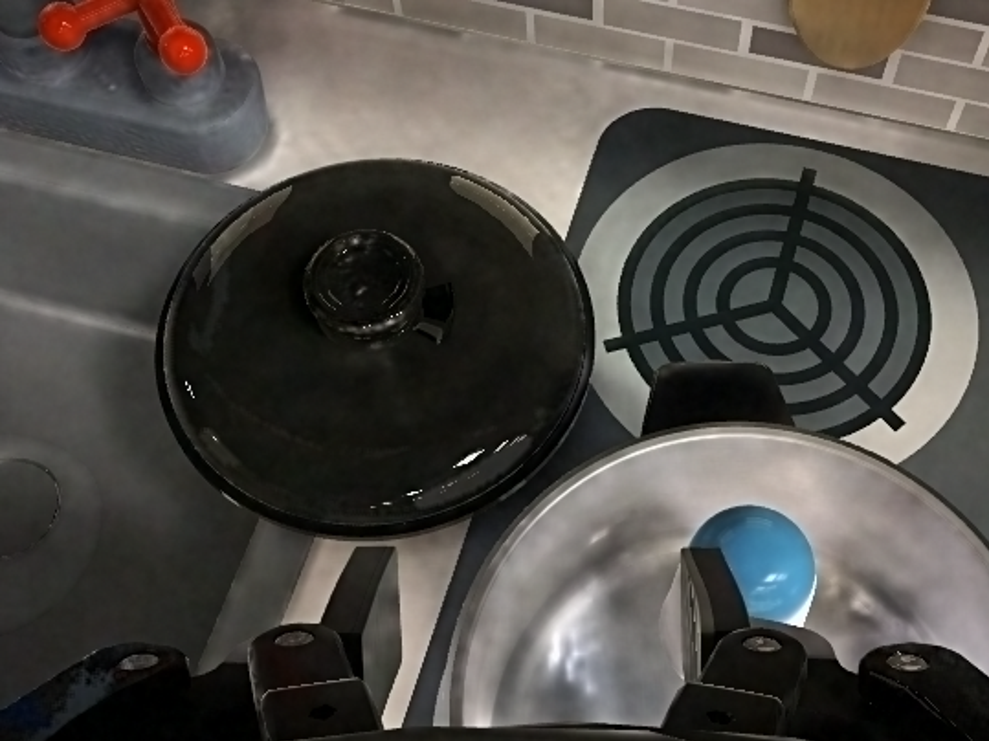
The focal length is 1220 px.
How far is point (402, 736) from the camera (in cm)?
7.8
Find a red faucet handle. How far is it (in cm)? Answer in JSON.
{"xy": [65, 17], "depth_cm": 31.8}
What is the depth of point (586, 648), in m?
0.306
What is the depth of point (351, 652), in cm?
16.7
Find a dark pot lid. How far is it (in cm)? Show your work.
Pixel: (344, 298)
Opposite edges: (156, 349), (594, 349)
Span in the image = 594 - 156 = 438 px
Physical span ~ 11.8 cm
Depth = focal length * physical span / span in the image = 1220 * 11.8 / 438 = 32.9 cm
